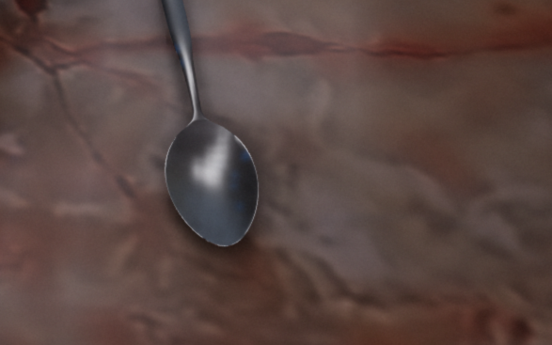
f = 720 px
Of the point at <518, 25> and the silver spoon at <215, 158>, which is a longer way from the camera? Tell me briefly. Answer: The point at <518, 25> sits farther back.
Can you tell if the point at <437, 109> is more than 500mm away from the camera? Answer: No.
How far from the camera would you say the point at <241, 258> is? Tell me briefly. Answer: About 334mm from the camera.
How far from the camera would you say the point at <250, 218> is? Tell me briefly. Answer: That's 327mm.
